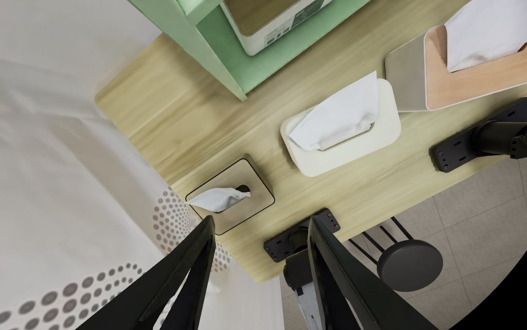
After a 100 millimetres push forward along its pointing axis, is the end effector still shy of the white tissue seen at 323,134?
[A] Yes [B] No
[A] Yes
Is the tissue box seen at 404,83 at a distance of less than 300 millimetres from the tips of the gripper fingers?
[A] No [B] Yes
[A] No
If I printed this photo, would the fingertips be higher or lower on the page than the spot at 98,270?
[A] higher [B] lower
[A] higher
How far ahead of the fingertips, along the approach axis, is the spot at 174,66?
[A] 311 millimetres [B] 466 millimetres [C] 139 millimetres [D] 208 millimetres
[A] 311 millimetres
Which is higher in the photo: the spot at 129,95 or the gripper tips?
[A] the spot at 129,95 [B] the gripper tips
[A] the spot at 129,95
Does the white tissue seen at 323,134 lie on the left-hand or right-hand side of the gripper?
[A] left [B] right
[B] right
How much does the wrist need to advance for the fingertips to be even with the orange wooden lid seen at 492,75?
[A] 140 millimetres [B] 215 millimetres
[B] 215 millimetres
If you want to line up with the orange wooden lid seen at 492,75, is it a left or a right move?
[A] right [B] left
[A] right
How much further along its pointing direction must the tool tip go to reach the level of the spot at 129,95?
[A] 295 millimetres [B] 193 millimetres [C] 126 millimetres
[A] 295 millimetres
